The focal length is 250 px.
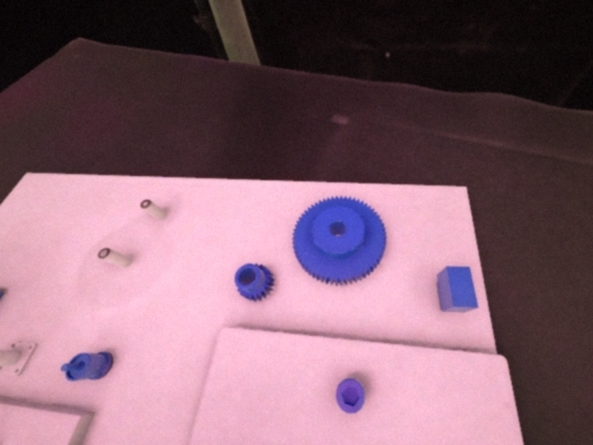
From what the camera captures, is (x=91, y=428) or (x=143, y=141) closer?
(x=91, y=428)

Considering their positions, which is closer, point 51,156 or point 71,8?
point 51,156

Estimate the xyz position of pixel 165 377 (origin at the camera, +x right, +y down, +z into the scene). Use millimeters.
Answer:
(-72, 89, 156)

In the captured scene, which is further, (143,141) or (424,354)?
(143,141)

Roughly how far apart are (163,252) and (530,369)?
24.2cm

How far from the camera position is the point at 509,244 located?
5.93 inches

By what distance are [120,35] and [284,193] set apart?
30.16 inches

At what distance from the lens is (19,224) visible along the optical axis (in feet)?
0.783

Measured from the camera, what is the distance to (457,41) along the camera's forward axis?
20.24 inches

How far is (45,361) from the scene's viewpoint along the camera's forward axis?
177 millimetres

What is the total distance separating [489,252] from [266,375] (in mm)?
158

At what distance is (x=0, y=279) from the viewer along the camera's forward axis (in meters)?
0.215

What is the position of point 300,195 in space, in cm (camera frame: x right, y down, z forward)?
(0.6, -2.2, 19.6)

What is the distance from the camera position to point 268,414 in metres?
0.124

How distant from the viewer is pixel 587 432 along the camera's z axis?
10.4 centimetres

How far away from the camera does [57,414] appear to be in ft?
0.498

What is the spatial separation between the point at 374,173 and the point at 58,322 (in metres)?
0.243
